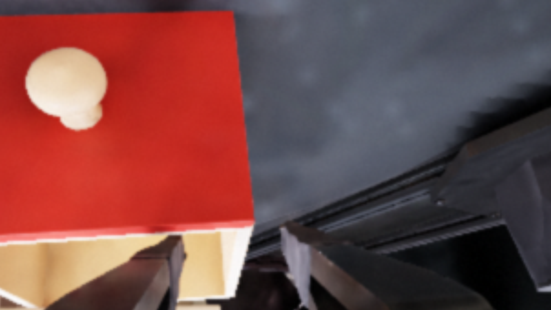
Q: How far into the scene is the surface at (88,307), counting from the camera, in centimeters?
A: 8 centimetres
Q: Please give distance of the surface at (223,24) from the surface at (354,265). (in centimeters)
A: 11 centimetres
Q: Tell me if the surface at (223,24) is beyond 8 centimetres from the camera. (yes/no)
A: yes
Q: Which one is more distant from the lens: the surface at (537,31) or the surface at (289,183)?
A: the surface at (289,183)
